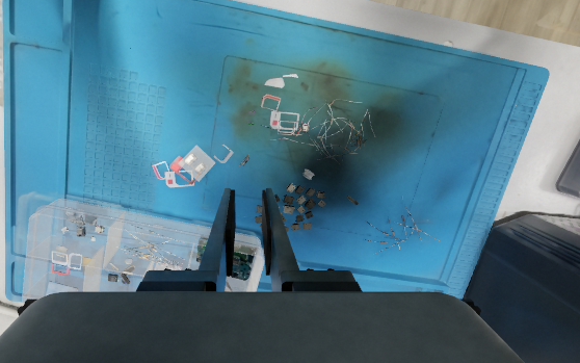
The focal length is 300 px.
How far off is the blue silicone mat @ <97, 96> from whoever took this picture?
221 mm.

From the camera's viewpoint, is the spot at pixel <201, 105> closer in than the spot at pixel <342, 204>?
Yes.

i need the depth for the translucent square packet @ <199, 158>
246 mm.

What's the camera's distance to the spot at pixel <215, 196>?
267 mm.

